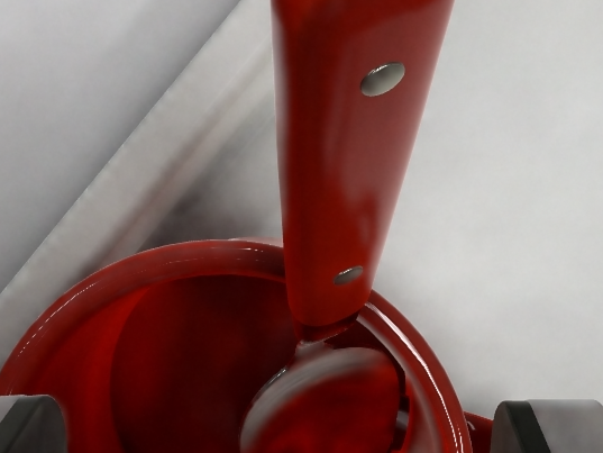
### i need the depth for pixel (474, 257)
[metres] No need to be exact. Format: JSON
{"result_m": 0.24}

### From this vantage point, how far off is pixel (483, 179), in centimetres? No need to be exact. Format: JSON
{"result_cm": 24}

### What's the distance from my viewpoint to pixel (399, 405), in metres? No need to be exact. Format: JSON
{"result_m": 0.23}

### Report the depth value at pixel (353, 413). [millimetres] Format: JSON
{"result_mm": 230}

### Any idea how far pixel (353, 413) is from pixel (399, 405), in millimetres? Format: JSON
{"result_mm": 12}

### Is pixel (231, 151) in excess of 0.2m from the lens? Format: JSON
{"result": true}

